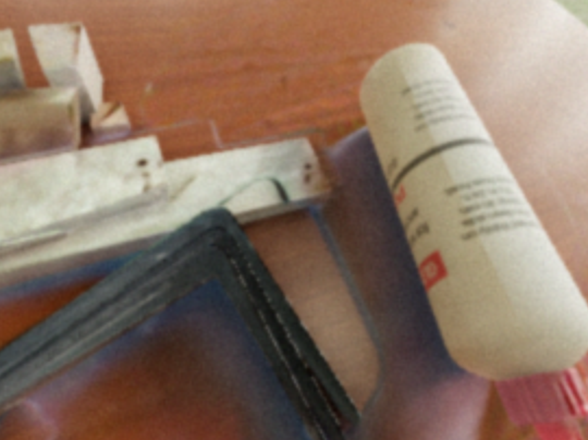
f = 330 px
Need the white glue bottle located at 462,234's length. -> about 181 mm
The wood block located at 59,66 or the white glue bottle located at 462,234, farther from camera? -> the wood block
